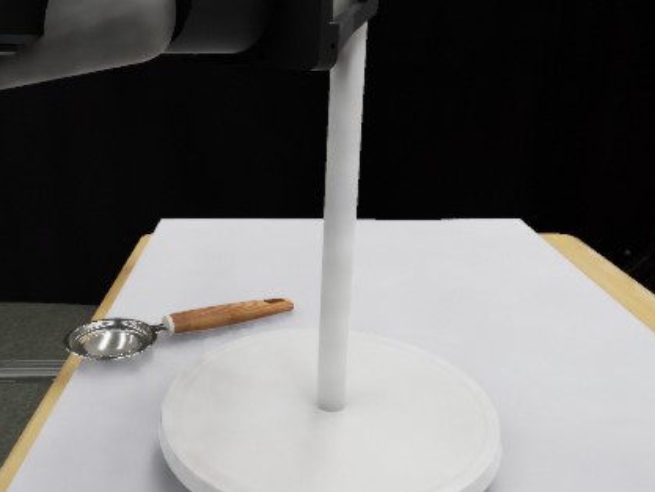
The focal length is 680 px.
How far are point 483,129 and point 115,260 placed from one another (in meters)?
1.170

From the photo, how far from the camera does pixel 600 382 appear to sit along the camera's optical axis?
0.538 meters

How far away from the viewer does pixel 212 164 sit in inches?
76.35

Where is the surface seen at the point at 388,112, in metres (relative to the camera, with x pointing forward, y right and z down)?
(2.014, 0.184, -0.401)

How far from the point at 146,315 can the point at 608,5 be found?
5.927ft

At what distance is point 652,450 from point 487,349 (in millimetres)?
157

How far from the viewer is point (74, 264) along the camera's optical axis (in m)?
2.056

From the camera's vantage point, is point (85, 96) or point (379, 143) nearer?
point (85, 96)

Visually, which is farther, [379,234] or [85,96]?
[85,96]

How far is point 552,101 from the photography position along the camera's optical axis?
6.590 ft

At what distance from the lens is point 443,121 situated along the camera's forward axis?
2.023 meters

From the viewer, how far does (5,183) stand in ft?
6.484

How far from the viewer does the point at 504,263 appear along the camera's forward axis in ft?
2.596

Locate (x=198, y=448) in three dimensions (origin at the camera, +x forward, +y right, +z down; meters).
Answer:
(0.385, -0.072, 0.112)

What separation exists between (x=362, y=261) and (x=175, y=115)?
1283 millimetres

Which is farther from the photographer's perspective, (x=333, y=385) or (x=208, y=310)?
(x=208, y=310)

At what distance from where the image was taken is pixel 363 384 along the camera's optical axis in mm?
461
